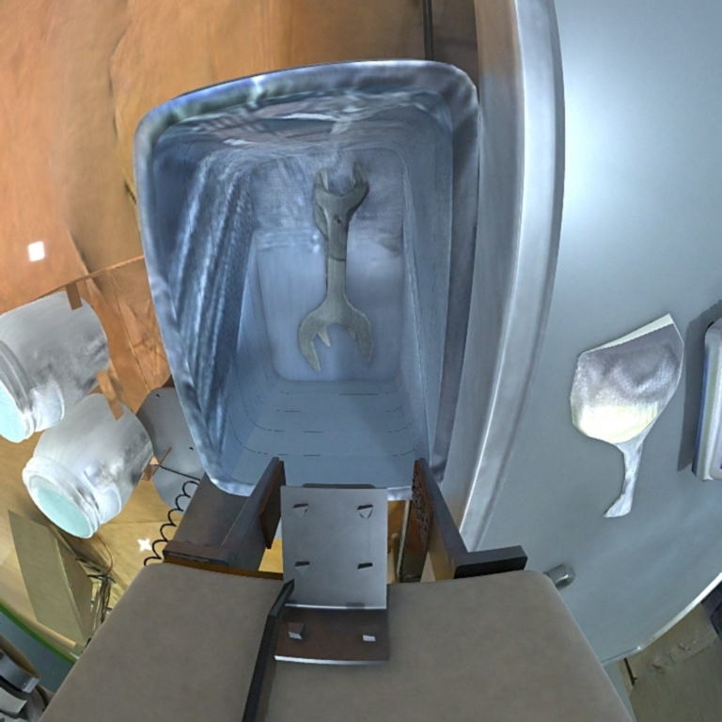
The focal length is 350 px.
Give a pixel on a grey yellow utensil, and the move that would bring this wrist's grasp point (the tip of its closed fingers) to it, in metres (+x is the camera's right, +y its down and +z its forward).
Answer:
[635, 376], offset (0.239, -0.053, 0.046)

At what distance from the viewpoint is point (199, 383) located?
387mm

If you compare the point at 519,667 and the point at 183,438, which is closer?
the point at 519,667

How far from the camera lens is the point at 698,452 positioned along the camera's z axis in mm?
279

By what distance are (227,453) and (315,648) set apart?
420 mm

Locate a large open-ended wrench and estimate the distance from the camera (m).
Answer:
[309,326], 0.605 m

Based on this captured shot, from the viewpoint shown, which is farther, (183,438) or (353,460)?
(183,438)

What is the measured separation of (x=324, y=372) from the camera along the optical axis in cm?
66.3

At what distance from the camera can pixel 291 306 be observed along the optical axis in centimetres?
60.9

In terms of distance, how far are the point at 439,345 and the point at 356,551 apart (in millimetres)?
309

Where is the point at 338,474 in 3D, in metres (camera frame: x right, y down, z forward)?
(-0.030, 0.152, 0.456)

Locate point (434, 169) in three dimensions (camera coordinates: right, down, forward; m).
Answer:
(0.079, -0.205, 0.334)

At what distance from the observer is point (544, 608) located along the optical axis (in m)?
0.073

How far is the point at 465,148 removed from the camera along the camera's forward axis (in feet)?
0.881

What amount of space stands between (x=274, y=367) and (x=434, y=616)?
613 millimetres

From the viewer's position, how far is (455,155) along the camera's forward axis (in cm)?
27.2

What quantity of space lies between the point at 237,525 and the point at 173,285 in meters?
0.292

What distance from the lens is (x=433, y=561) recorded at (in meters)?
0.134

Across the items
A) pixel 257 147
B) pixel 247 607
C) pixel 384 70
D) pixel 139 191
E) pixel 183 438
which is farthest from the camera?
pixel 183 438
